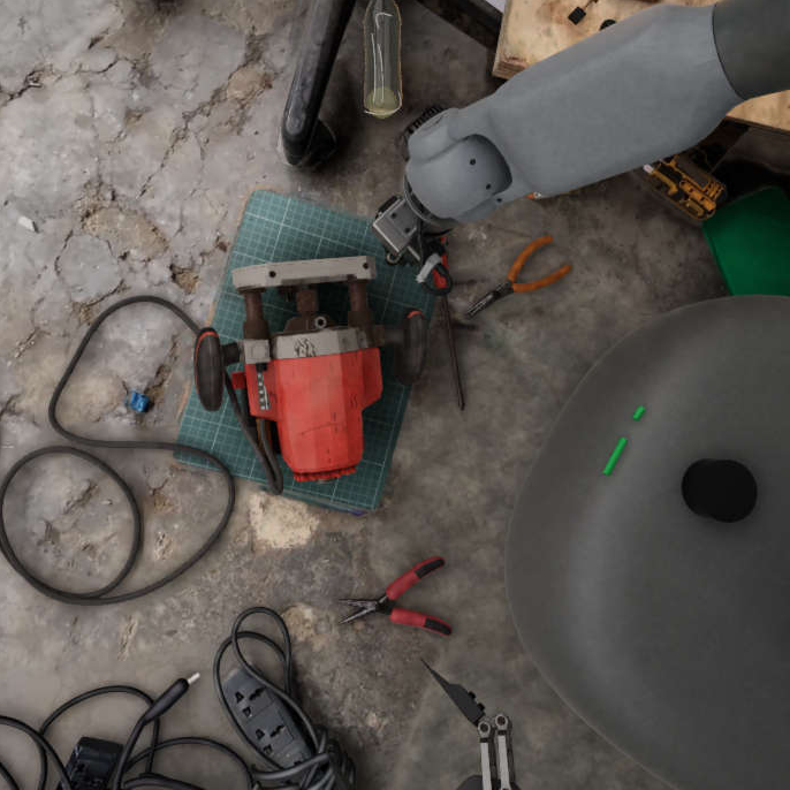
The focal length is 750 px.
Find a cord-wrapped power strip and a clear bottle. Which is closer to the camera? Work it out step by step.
Cord-wrapped power strip: pixel (282, 753), depth ≈ 89.4 cm
Clear bottle: pixel (387, 88), depth ≈ 99.3 cm
Comparison: 89.4 < 99.3
Closer: cord-wrapped power strip
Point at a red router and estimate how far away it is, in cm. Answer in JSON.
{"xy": [304, 382], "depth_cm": 87.3}
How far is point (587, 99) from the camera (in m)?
0.559
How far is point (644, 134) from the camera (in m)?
0.557
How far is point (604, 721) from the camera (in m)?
0.765
